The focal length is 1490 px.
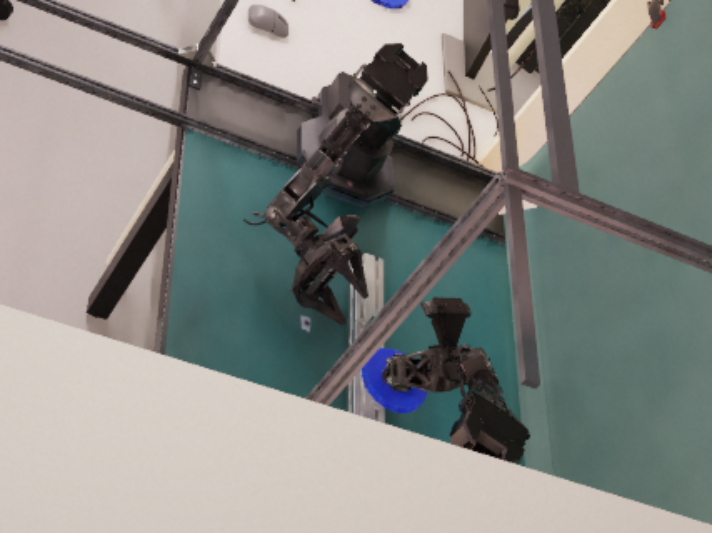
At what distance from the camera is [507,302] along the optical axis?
2962 mm

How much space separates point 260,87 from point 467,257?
53.2 cm

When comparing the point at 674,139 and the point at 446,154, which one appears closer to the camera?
the point at 674,139

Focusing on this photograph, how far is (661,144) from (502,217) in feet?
1.72

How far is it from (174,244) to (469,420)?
0.80 m

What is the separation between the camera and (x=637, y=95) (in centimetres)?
280.3

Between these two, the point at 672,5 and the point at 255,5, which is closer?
the point at 672,5

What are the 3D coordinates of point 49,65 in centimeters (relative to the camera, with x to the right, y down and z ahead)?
(-55.6, -36.4, 271.4)

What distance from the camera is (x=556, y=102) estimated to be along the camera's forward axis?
62.23 inches

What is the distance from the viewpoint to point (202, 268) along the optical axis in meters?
2.62

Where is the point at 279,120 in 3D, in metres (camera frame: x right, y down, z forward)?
(-0.152, -0.289, 2.959)

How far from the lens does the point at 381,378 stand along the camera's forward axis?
2.53 m

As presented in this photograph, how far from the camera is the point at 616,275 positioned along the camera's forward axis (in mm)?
2667

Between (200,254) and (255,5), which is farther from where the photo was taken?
(255,5)

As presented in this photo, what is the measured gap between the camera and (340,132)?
2.57 meters

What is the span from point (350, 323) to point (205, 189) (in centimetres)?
36.5

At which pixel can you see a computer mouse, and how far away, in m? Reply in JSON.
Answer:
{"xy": [267, 14], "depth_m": 3.112}

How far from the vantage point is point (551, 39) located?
1.65 meters
